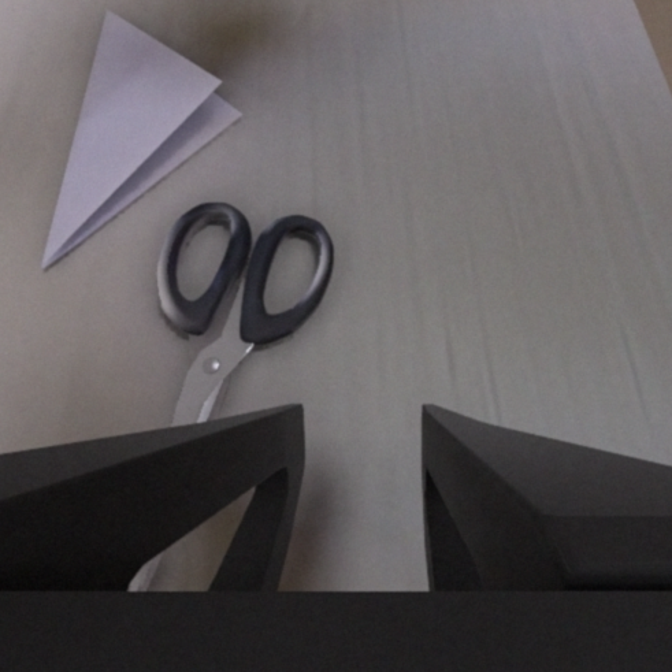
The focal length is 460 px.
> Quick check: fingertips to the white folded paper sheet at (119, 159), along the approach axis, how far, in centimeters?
It's 9.7 cm.
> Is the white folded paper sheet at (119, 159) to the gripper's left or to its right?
Pretty sure it's left.
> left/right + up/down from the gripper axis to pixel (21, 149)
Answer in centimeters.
Shift 15.5 cm left and 6.9 cm up.
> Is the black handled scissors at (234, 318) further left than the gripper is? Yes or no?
Yes.
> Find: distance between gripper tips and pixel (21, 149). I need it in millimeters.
Looks like 204 mm.
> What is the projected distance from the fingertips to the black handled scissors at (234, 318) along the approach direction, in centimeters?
Approx. 6.5 cm.
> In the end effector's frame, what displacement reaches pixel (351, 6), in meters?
You'd move 0.017 m left, 0.144 m up and 0.163 m forward.
